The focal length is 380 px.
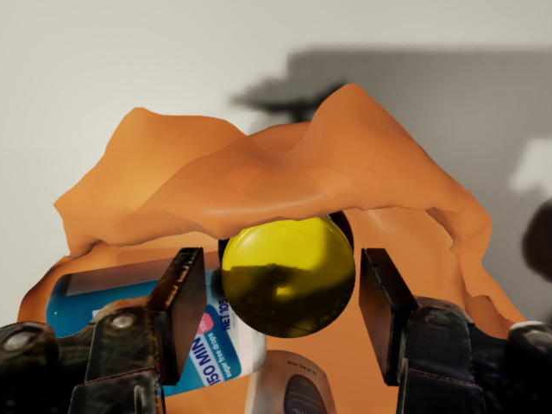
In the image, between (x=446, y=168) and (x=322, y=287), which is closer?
(x=322, y=287)

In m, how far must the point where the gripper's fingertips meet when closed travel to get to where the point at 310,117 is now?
0.112

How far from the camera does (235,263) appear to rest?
11.0cm

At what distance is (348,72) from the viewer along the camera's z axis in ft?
0.688

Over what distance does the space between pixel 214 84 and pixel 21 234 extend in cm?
13.8

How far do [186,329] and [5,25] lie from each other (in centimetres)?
20.5

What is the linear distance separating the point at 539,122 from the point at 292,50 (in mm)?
146

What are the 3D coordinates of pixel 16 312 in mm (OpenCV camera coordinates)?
(-151, 62, 226)

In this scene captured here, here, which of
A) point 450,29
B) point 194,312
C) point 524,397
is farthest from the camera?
point 450,29

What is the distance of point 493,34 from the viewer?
8.17 inches

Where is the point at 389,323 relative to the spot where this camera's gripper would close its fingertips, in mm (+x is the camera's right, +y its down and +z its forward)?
(24, 6, -40)

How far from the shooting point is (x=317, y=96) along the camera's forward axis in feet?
0.693

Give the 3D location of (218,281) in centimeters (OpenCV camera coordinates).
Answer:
(-2.6, 3.4, 17.5)

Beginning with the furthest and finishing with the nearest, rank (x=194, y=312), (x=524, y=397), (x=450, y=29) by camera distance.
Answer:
(x=450, y=29)
(x=194, y=312)
(x=524, y=397)

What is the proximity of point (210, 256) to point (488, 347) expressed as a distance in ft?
0.465

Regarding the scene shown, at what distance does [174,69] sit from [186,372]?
0.156 m

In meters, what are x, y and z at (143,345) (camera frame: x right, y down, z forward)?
(-0.025, 0.026, 0.072)

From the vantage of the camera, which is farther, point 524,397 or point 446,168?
point 446,168

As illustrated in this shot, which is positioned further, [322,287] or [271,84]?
[271,84]

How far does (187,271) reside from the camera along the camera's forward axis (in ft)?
0.347

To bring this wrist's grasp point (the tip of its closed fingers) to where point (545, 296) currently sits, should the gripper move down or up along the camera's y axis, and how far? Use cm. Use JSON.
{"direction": "down", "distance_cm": 3.2}

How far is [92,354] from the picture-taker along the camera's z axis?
70 mm

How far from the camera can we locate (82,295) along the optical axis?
15.7cm

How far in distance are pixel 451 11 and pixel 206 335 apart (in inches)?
8.36

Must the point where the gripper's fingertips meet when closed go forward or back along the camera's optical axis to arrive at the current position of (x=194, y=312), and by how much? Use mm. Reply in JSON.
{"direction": "back", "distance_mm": 18}

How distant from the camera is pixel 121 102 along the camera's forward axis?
0.211m

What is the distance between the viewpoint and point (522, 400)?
0.071 metres
